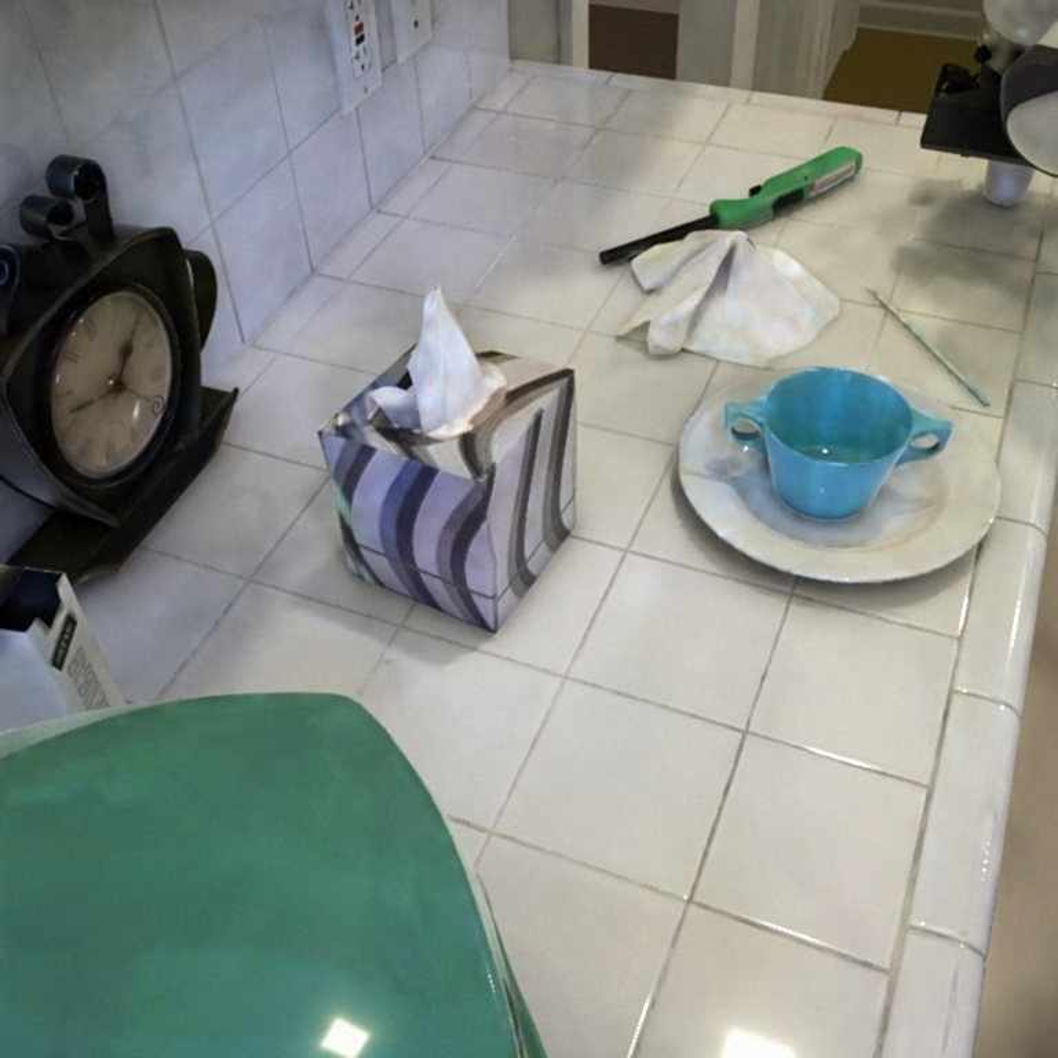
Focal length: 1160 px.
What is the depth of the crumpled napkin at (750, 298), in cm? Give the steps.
True size ≈ 16.3 cm
Opposite edges: (642, 285), (838, 310)
Apparent size = √((838 − 642)² + (310 − 285)²) = 198 px
Depth = focal length × true size ÷ apparent size = 1160 × 16.3 ÷ 198 = 95.5 cm
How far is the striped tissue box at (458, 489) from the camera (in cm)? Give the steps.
True size ≈ 15.6 cm
Opposite edges: (332, 489), (575, 489)
Apparent size = 575 − 332 = 243 px
Depth = focal length × true size ÷ apparent size = 1160 × 15.6 ÷ 243 = 74.5 cm
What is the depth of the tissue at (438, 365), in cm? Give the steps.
True size ≈ 6.9 cm
Opposite edges: (403, 426), (461, 328)
Apparent size = √((461 − 403)² + (426 − 328)²) = 114 px
Depth = focal length × true size ÷ apparent size = 1160 × 6.9 ÷ 114 = 70.2 cm
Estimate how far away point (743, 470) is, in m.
0.815
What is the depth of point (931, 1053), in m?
0.541
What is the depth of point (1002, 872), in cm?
160.0
